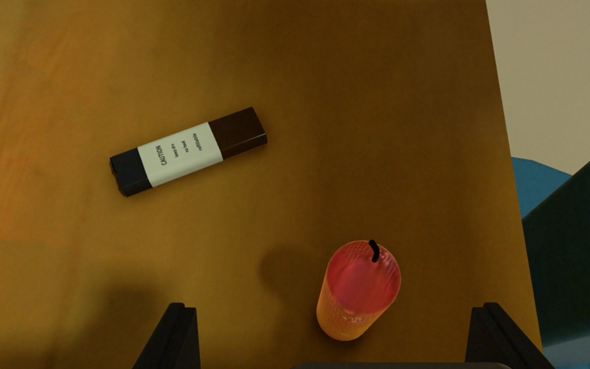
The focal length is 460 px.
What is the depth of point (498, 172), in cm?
25.9
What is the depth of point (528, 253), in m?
0.50
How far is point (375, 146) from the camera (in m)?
0.27
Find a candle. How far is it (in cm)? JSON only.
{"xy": [351, 292], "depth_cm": 15.4}
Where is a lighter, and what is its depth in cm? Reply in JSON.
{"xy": [206, 141], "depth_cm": 25.5}
